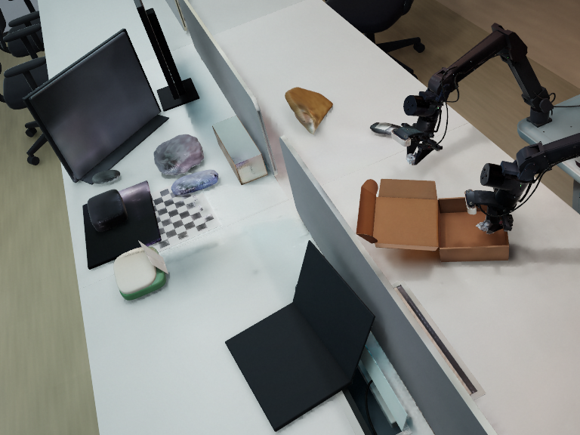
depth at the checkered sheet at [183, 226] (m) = 2.02
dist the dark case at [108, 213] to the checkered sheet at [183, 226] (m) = 0.27
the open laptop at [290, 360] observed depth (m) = 1.54
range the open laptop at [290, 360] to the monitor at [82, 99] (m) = 1.34
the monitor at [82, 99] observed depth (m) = 2.24
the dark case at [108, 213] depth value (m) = 2.06
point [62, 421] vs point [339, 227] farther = point [62, 421]
